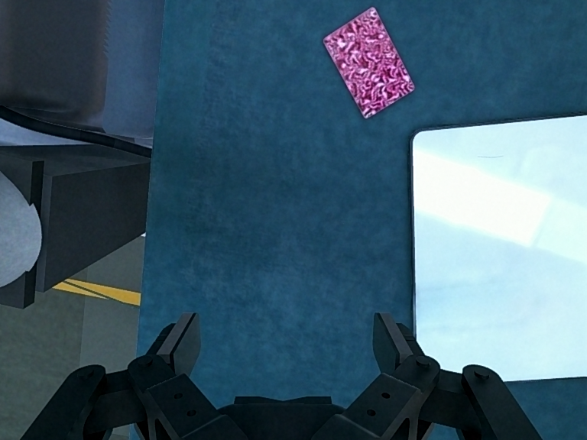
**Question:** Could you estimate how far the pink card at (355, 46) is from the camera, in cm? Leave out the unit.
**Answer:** 35

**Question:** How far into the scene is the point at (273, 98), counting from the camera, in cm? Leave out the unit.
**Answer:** 36

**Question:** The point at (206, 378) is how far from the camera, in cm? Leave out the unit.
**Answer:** 44

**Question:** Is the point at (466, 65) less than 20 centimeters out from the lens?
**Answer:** no

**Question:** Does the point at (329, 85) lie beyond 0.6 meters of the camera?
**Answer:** no

